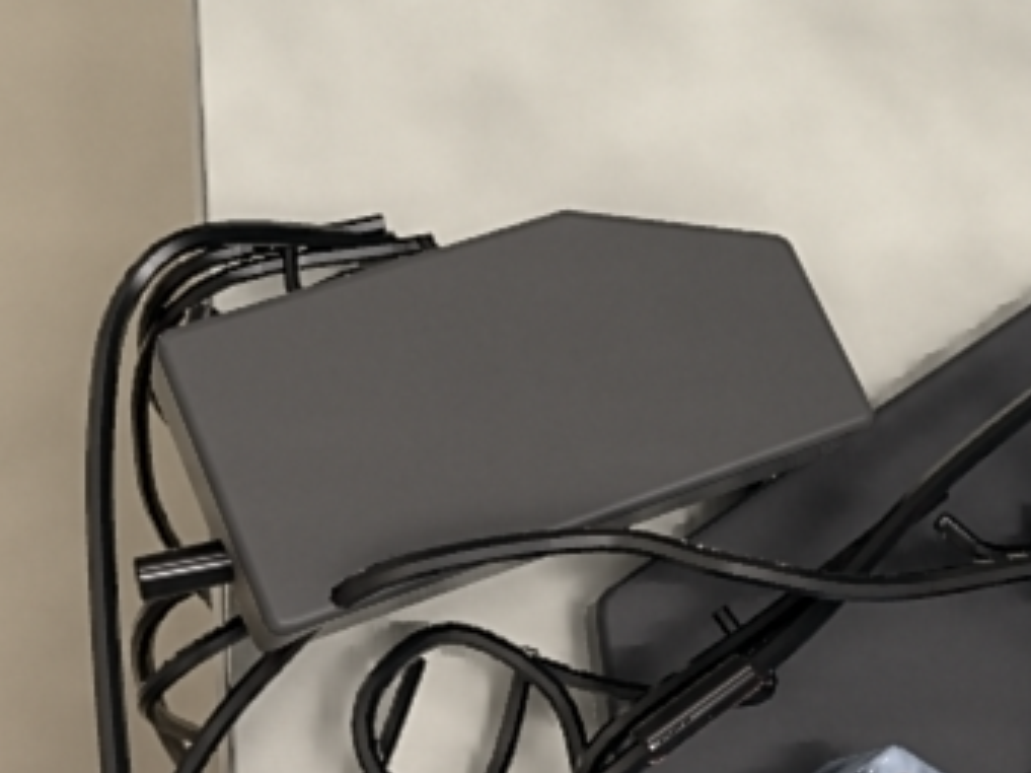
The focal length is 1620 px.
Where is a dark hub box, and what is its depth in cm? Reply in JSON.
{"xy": [667, 397], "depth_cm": 35.1}
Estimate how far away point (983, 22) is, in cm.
45.1
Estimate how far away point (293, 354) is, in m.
0.342
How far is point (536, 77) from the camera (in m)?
0.423
